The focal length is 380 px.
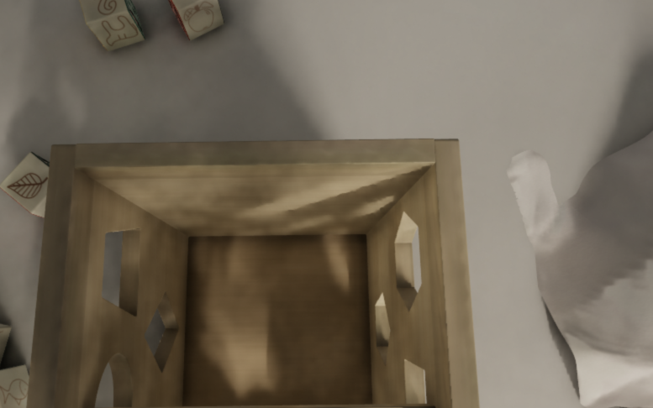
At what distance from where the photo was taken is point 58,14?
29.9 centimetres

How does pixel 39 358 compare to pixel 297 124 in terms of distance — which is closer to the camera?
pixel 39 358

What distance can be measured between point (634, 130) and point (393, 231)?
232 millimetres

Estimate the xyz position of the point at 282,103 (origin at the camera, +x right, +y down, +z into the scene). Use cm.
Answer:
(-3.5, -7.3, 29.3)

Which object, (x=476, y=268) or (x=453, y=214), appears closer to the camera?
(x=453, y=214)

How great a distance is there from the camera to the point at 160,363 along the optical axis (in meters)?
0.200

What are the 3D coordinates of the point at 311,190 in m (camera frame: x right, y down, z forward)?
(-0.007, -0.005, 0.161)

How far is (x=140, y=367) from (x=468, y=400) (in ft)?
0.467

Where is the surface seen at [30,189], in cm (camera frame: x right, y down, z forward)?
(-18.9, -0.9, 23.2)

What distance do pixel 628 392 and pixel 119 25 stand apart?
413 mm

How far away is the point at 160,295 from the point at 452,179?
6.19 inches

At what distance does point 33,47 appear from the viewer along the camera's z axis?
11.45 inches

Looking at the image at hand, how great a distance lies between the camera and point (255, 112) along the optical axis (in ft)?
0.952

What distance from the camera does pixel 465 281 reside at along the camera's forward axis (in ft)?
0.411

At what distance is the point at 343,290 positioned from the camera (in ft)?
0.833

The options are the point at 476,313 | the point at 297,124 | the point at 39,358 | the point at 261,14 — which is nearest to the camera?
the point at 39,358

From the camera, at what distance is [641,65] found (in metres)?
0.321

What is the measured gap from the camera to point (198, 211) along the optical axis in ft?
0.623

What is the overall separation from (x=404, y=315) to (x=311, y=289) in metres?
0.096

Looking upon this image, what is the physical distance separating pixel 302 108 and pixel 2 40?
0.236 metres

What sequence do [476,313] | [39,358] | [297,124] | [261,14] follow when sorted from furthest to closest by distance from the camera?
[261,14] → [297,124] → [476,313] → [39,358]

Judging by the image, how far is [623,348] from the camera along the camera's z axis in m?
0.237

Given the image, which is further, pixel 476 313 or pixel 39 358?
pixel 476 313
